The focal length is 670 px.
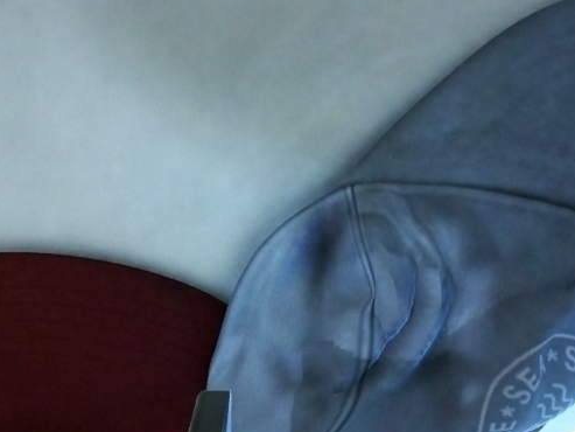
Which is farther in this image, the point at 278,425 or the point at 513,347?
the point at 278,425

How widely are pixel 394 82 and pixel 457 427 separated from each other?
11.1cm

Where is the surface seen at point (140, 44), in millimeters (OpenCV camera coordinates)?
(-43, -50, 198)

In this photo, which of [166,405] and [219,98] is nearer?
[219,98]

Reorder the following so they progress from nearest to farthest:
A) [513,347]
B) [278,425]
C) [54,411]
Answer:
[513,347]
[278,425]
[54,411]

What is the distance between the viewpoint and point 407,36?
21.3 cm

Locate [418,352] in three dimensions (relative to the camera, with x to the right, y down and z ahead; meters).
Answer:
(0.040, 0.042, 0.206)

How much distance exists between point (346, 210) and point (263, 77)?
0.170ft

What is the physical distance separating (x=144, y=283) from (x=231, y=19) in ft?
0.317

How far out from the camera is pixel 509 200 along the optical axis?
0.211m

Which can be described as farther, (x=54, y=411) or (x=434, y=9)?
(x=54, y=411)

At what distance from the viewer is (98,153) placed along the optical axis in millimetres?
214

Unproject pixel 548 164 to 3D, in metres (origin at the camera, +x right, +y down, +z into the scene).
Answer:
(0.082, -0.016, 0.210)

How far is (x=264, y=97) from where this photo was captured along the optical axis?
21.5 centimetres

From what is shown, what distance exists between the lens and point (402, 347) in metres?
0.207

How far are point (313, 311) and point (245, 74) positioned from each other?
82mm

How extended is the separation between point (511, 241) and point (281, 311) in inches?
3.15

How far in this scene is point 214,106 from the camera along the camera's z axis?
0.213 metres

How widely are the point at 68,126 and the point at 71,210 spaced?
30 mm

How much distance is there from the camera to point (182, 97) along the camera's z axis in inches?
8.24

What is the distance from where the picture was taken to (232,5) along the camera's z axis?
0.647 ft

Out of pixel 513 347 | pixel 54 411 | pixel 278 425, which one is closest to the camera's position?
pixel 513 347

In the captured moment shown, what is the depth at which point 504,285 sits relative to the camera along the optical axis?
210 millimetres
